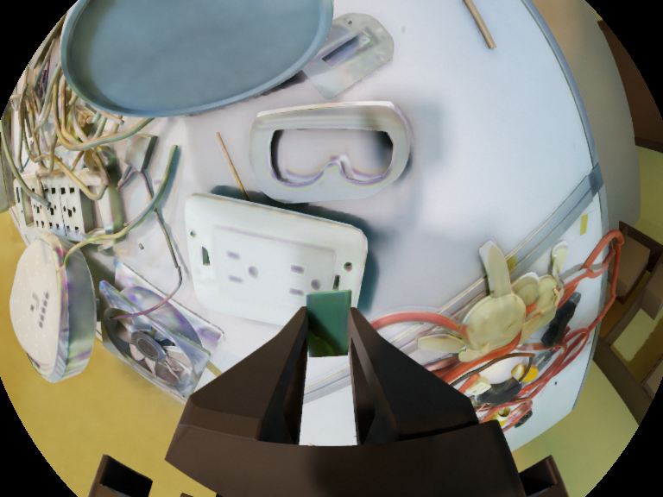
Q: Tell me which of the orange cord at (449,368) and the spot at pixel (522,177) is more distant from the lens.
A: the orange cord at (449,368)
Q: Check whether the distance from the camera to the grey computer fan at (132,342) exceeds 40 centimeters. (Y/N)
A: N
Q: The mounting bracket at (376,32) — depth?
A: roughly 10.2 centimeters
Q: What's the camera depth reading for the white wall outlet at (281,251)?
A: roughly 13.5 centimeters
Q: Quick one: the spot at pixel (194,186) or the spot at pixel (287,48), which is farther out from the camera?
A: the spot at pixel (194,186)
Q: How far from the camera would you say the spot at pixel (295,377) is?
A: roughly 9.2 centimeters
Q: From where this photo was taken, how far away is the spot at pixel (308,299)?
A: roughly 10.9 centimeters
